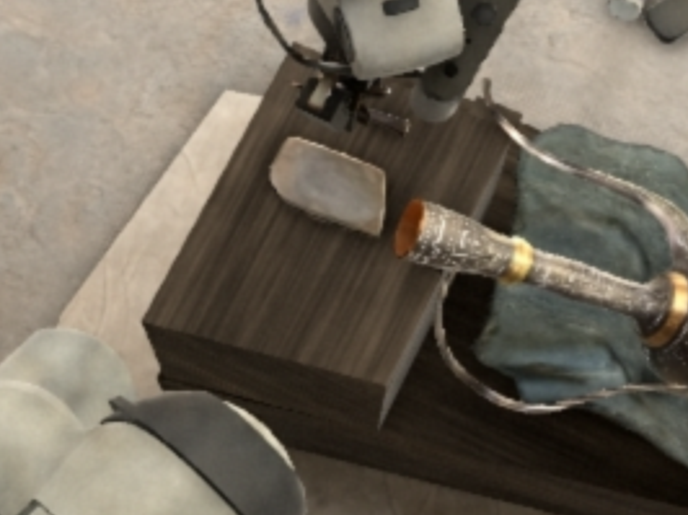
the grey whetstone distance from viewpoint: 1.061 meters
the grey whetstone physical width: 0.059 meters
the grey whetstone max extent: 0.096 meters
